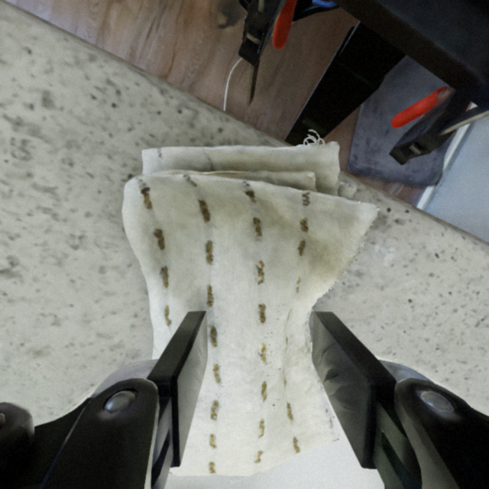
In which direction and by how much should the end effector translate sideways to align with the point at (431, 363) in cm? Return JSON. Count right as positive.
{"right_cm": 12.3}
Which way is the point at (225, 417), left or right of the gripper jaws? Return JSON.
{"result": "left"}
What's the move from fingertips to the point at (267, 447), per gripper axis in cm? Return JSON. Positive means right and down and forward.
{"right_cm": 0.5, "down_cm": 6.6, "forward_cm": 1.1}
